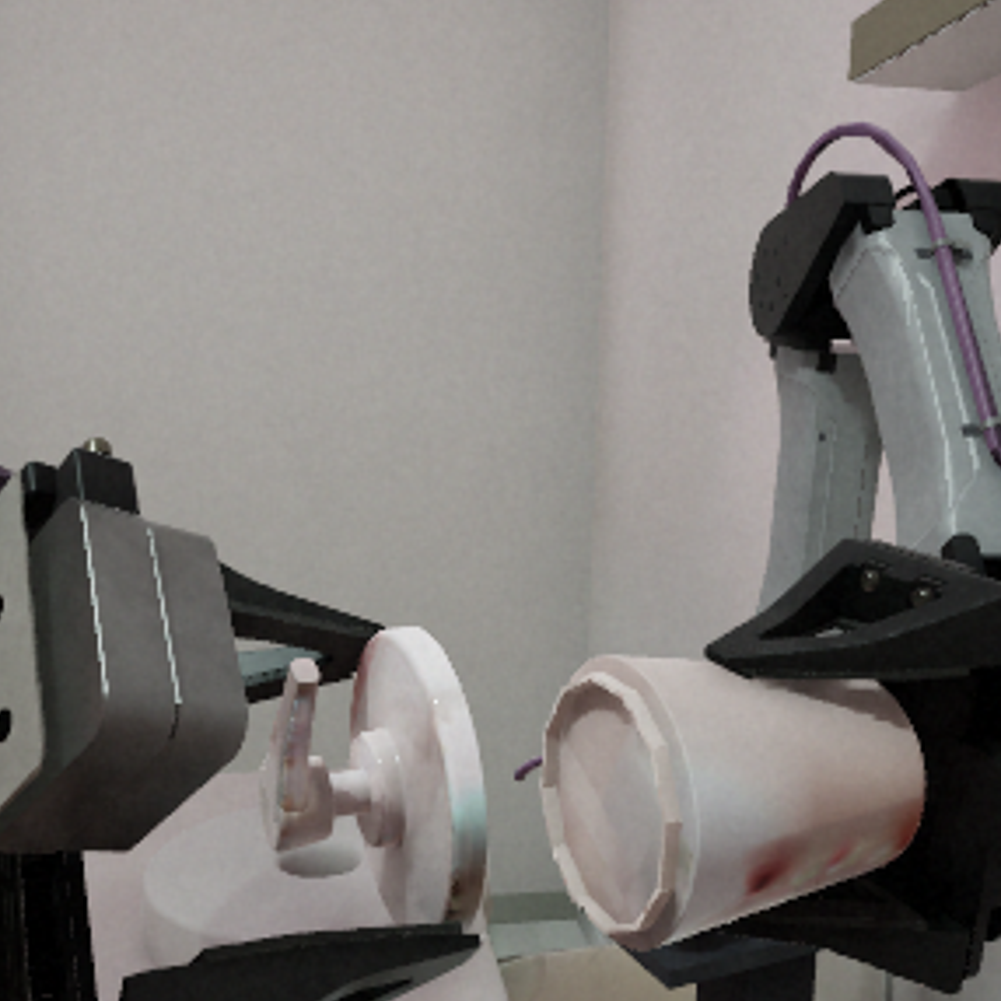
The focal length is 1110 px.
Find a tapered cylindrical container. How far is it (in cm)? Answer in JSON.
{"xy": [810, 796], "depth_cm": 27.8}
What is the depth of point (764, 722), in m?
0.279
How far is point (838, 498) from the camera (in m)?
0.618
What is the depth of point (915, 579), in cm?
31.2
